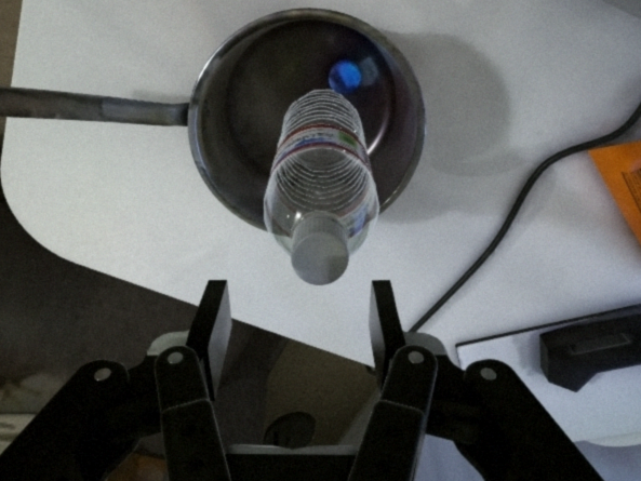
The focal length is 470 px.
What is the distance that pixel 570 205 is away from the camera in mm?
428

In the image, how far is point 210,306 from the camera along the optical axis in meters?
0.155

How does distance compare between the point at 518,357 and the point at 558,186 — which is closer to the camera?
the point at 558,186

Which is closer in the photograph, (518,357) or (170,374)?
(170,374)

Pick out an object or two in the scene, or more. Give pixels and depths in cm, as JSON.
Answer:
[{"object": "black bracket", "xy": [574, 361], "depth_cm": 48.9}, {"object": "water bottle", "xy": [324, 158], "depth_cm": 23.8}, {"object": "black power cord", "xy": [526, 189], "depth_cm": 41.3}]

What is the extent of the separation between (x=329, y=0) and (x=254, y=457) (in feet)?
1.063

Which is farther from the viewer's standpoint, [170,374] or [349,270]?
[349,270]

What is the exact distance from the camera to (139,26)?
0.348m

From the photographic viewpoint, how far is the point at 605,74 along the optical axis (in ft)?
1.213

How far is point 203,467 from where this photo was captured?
0.097 metres

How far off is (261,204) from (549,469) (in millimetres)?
281

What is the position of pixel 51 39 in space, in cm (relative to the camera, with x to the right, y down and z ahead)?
(-20.4, -15.2, 35.1)

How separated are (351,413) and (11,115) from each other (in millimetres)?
1584

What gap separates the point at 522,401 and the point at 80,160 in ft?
1.302

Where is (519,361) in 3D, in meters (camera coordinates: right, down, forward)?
(0.216, 0.132, 0.518)

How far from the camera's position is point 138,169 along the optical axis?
1.331ft

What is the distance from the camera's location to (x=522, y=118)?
1.269 ft

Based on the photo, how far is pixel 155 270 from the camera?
46.0 centimetres
